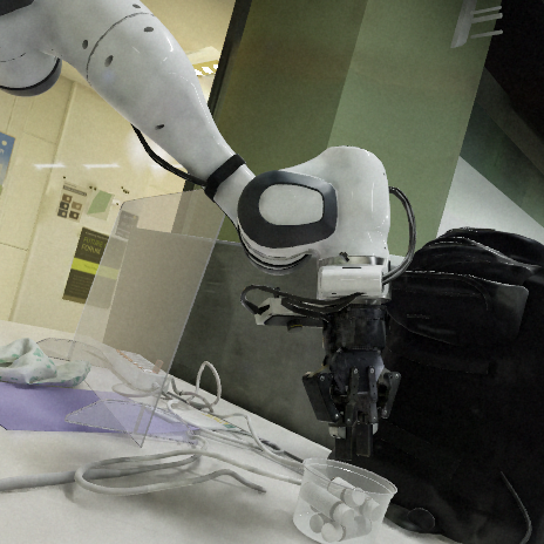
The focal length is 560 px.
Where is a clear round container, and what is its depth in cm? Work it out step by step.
Location: (361, 511)
Edge pixels: (299, 491), (383, 519)
Span in the image = sqrt((383 - 299)^2 + (519 - 491)^2) = 89 px
True span: about 10.2 cm
Distance = focal length * true span / span in the image = 560 * 10.2 / 89 = 64.2 cm
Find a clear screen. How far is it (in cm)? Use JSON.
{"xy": [154, 315], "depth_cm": 92.1}
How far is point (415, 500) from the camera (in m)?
0.794
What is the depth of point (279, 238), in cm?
61.4
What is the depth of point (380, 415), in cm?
67.5
